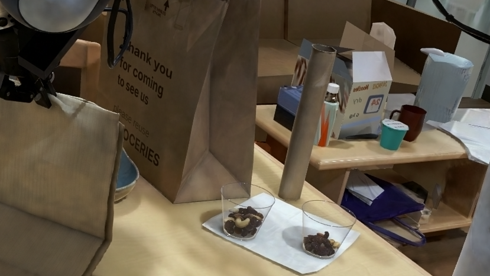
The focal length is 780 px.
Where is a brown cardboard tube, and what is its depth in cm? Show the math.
Position in the image: (317, 93)
Endpoints: (288, 200), (325, 45)
Size in the image = sqrt((325 - 288)^2 + (200 - 45)^2) = 159 px
Physical size ≈ 28.0 cm
Depth = focal length * physical size / size in the image = 780 * 28.0 / 159 = 137.4 cm
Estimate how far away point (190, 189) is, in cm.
133.9
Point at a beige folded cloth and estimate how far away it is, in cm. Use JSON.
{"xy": [54, 224], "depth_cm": 110.0}
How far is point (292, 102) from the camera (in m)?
2.707
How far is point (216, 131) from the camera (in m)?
1.337
